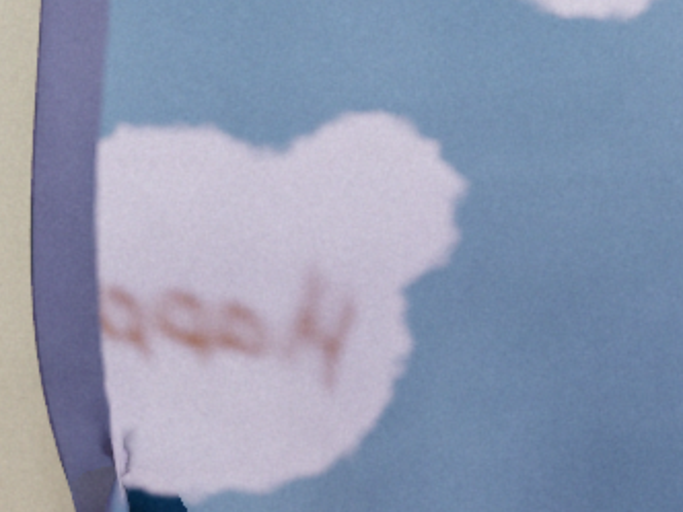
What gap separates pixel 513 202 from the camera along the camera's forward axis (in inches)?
6.07

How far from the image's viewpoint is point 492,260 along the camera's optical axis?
155 mm

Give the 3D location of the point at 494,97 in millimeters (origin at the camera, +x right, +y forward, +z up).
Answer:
(21, 152, 22)

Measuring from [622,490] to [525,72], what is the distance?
60mm

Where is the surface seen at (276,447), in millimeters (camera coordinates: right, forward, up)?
(-9, 155, -27)

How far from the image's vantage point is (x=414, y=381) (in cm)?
15.6

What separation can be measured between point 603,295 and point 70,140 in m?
0.077

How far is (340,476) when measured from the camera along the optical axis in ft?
0.513

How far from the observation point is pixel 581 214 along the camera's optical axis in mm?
156

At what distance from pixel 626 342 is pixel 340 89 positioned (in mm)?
53

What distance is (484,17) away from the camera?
0.493ft

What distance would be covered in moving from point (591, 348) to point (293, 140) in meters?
0.051

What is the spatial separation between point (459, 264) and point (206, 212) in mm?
36

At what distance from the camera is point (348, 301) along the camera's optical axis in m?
0.153

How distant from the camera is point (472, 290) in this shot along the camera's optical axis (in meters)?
0.155

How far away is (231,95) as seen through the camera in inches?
5.80

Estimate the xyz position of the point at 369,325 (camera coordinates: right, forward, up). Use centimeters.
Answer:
(0.4, 15.4, -1.0)

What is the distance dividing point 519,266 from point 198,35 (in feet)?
0.180
